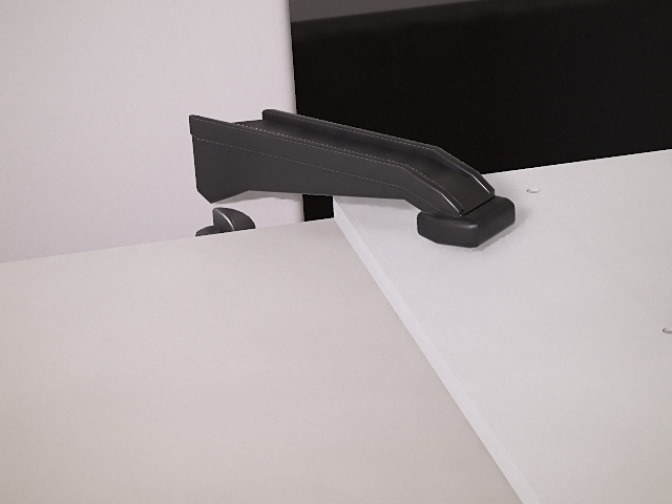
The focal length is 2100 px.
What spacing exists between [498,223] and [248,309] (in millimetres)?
68

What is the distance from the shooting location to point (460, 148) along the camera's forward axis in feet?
2.90

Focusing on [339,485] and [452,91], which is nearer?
[339,485]

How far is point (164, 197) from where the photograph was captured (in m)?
0.58

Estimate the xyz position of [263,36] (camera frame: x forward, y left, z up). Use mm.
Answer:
(568, 20, 58)

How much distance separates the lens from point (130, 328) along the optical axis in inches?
20.35

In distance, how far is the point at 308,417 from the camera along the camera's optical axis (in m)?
0.46

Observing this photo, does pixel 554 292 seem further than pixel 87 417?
Yes

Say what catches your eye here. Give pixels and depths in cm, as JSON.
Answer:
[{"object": "clamp", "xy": [240, 153], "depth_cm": 56.5}]

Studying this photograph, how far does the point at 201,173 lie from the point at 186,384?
0.11m

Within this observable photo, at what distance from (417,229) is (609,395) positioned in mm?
103

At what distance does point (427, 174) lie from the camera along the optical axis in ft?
1.77

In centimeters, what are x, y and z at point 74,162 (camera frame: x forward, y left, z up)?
(56.9, 7.1, 2.4)

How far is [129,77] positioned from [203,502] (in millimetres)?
168

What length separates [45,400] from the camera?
48.1 cm

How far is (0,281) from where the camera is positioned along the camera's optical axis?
21.68 inches

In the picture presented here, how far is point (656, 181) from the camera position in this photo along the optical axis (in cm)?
57.2
